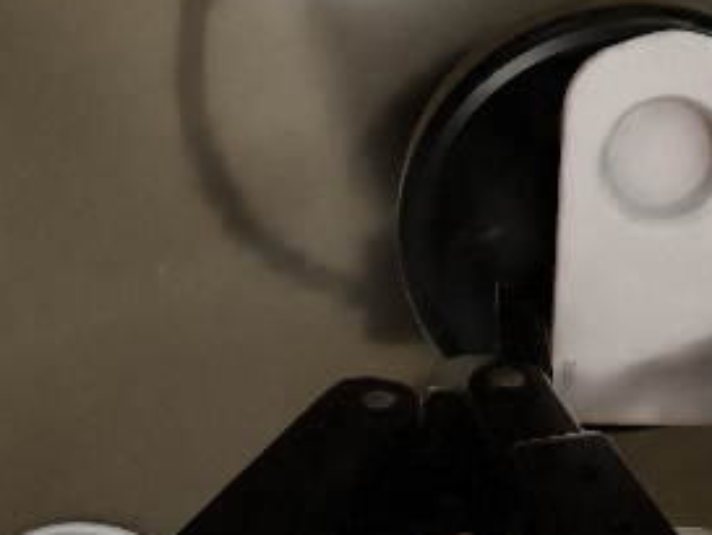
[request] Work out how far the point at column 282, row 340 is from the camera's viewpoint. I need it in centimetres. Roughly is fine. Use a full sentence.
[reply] Looking through the camera, the point at column 282, row 340 is about 23 cm away.
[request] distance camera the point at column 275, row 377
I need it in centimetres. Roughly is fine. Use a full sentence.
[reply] The z-distance from the camera to the point at column 275, row 377 is 23 cm.
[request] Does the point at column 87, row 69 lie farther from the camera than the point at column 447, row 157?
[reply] Yep
